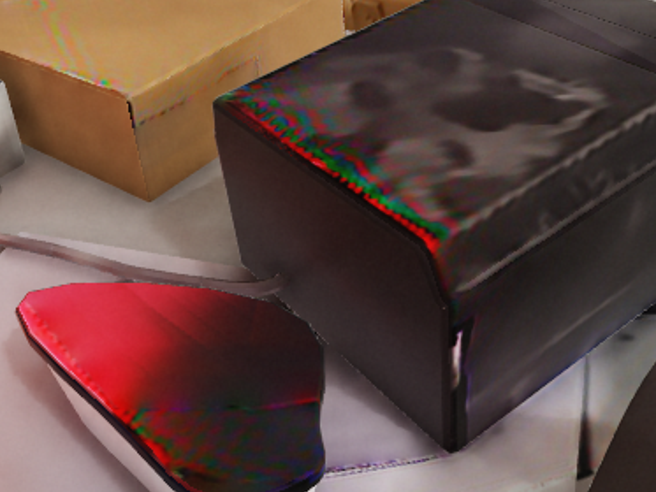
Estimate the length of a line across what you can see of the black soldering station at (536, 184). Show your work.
Actual size ≈ 13.0 cm
Endpoints: (414, 3), (629, 322)
Size in the image = √((629 - 414)² + (322 - 3)²) = 385 px
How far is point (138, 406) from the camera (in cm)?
23.3
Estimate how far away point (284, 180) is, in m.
0.263
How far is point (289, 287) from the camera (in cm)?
29.9
